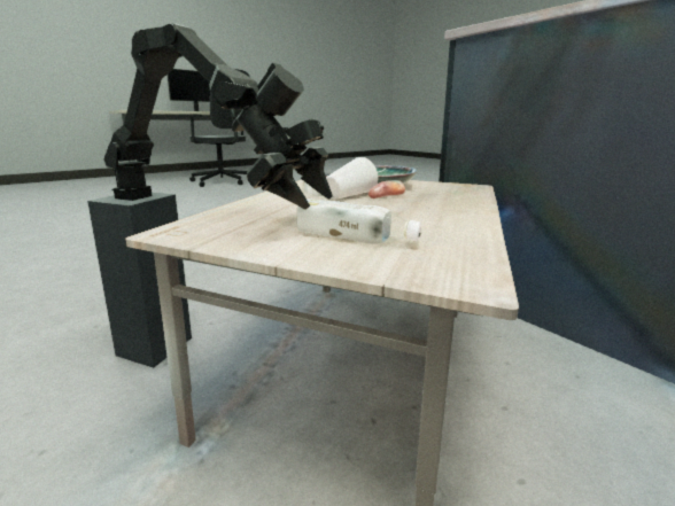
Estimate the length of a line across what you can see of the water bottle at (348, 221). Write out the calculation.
Physical size ≈ 19.0 cm
Edges: (296, 216), (407, 228)
Size in pixels = √((407 − 296)² + (228 − 216)²) = 112 px
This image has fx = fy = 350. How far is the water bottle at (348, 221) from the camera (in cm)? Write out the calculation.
Distance from the camera = focal length × physical size / size in pixels = 350 × 19.0 / 112 = 59.4 cm
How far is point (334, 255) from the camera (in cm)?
51.5
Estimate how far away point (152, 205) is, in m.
0.87
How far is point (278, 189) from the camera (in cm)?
56.8
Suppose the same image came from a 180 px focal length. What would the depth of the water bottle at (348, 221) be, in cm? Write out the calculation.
Distance from the camera = focal length × physical size / size in pixels = 180 × 19.0 / 112 = 30.5 cm
